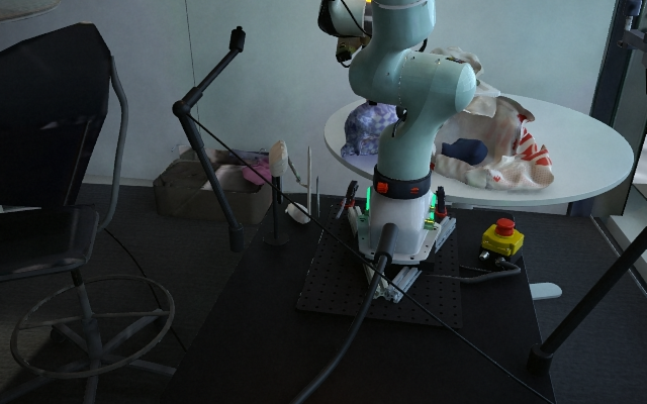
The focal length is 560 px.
<question>Now find how far the tall chair at pixel 32,107 is from the stop switch at pixel 499,246.
A) 7 ft
B) 2 ft
C) 4 ft
D) 3 ft</question>
<answer>C)</answer>
<question>Is the stop switch at pixel 499,246 nearer the camera than the tall chair at pixel 32,107 is?
A) No
B) Yes</question>
<answer>B)</answer>
<question>which is nearer, the spot at 552,184 or the spot at 505,16
A) the spot at 552,184
B) the spot at 505,16</question>
<answer>A)</answer>
